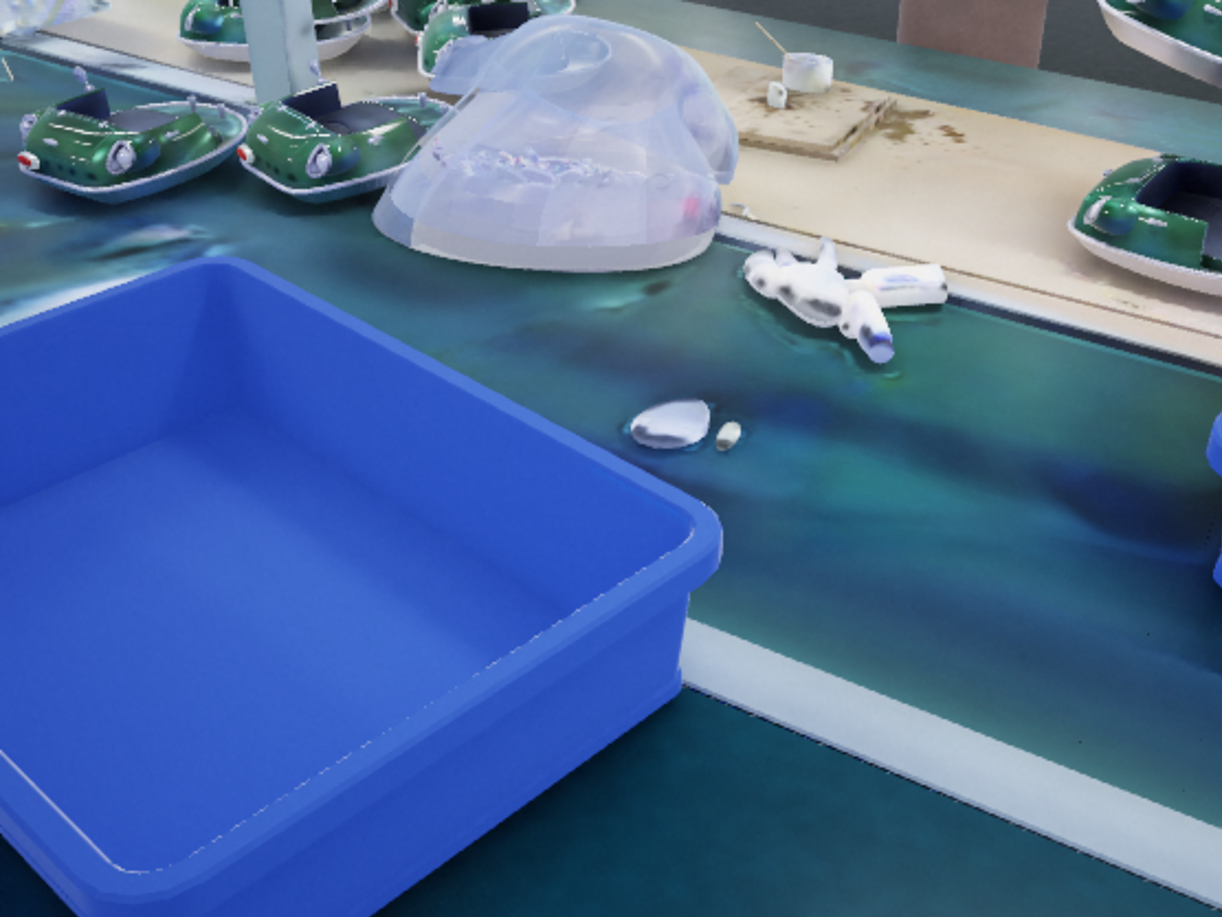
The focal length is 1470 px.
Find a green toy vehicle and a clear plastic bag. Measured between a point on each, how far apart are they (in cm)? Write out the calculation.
Green toy vehicle: at (291, 155), depth ≈ 114.5 cm
Clear plastic bag: at (623, 117), depth ≈ 101.8 cm
Offset in the image plane ≈ 26.5 cm
Depth offset = 114.5 - 101.8 = 12.7 cm
Straight-line distance = sqrt(offset in the image plane^2 + depth offset^2) = sqrt(26.5^2 + 12.7^2) = 29.4 cm
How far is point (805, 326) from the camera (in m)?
1.025
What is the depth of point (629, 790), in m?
0.653
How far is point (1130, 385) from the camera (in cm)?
96.4
